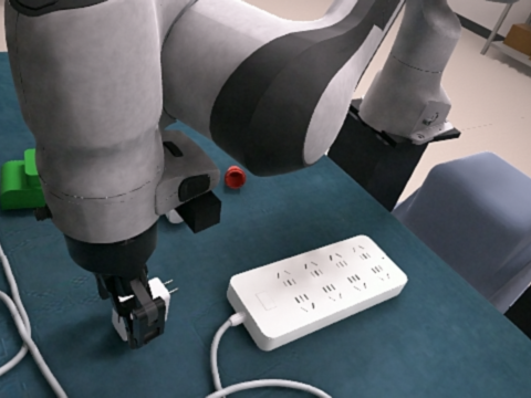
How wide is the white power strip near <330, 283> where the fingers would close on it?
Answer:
9 cm.
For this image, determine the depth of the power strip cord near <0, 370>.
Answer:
44 cm.
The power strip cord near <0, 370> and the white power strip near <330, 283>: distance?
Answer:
36 cm.
